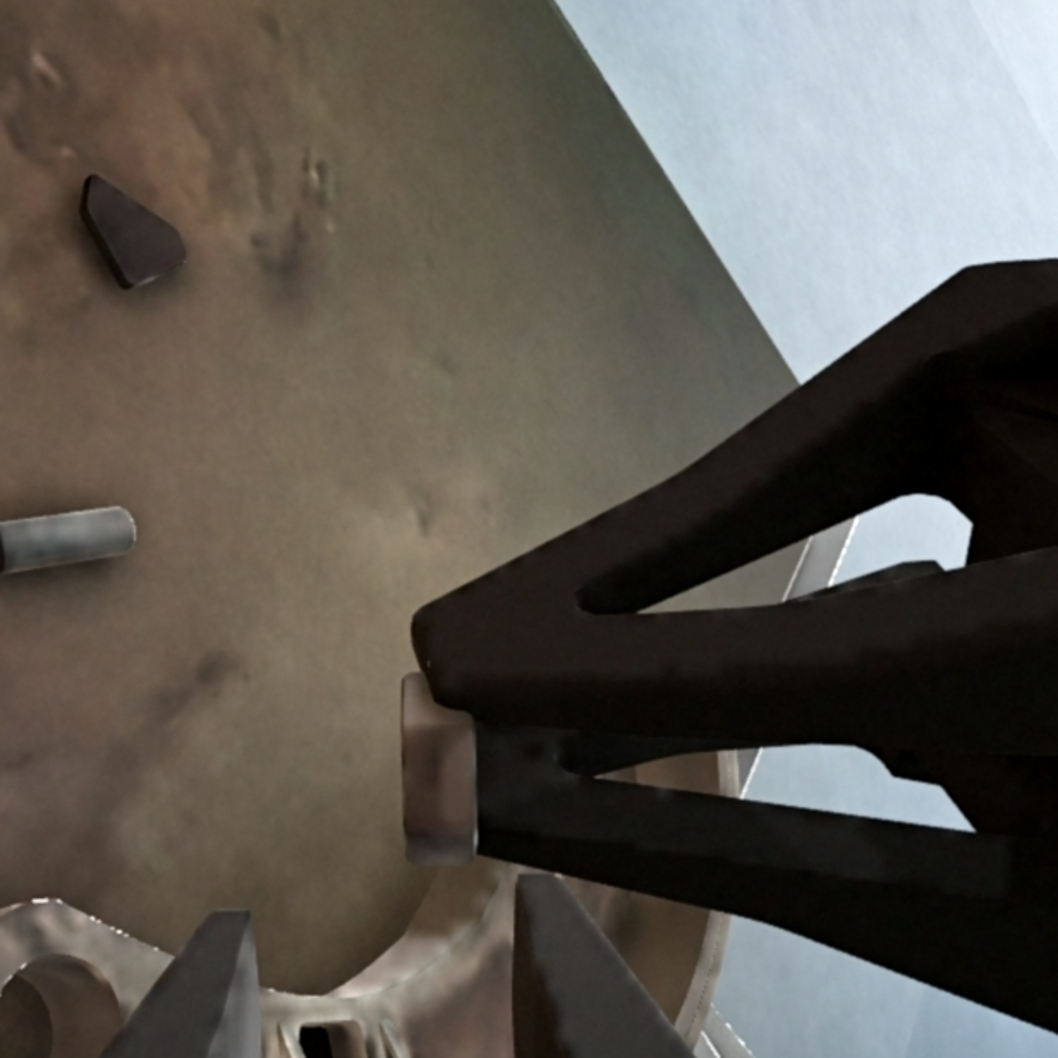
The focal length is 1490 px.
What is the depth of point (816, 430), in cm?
14.8
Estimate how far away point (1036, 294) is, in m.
0.151
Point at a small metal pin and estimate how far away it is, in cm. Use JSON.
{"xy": [98, 529], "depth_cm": 29.6}
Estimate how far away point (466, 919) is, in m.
0.302
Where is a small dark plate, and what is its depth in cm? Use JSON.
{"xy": [158, 249], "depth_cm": 33.4}
